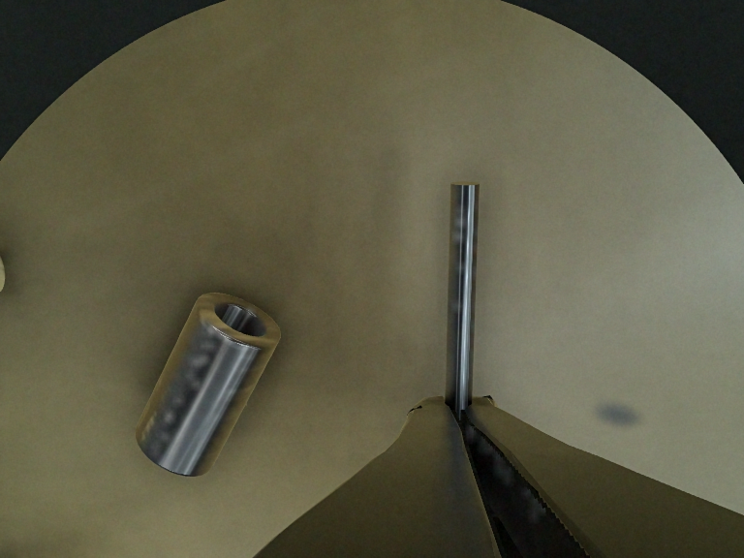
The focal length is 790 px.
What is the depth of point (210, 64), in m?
0.108
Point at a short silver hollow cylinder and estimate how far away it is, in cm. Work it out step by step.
Pixel: (206, 417)
Edge pixels: (163, 468), (246, 302)
Apparent span = √((246 - 163)² + (468 - 302)²) = 186 px
Physical span ≈ 2.7 cm
Depth = focal length · physical span / apparent span = 790 · 2.7 / 186 = 11.5 cm
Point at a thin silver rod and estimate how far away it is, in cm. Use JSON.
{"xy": [455, 335], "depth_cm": 10.5}
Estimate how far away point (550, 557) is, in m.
0.062
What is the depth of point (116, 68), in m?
0.109
